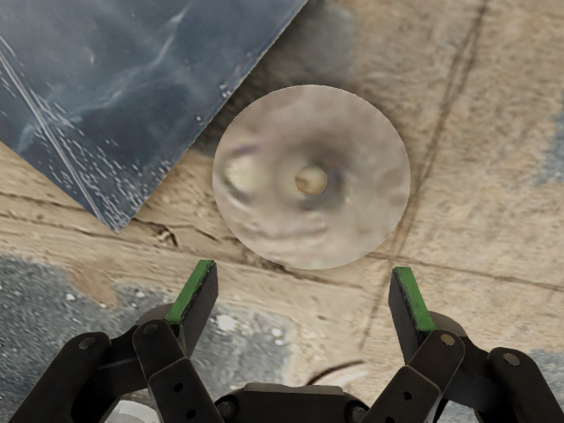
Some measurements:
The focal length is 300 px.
The forward offset of the disc at (379, 160) from the gripper's fingertips along the approach axis is 7 mm.
To be level with the surface at (333, 202), the gripper must still advance 18 mm.
From the hand's current position, the disc at (379, 160) is to the right.
Relative to the gripper, the surface at (333, 202) is on the right.
Measured along the approach axis, the fingertips are short of the surface at (321, 130) by 9 mm.
Compared with the jaws, the surface at (329, 129) is off to the right.
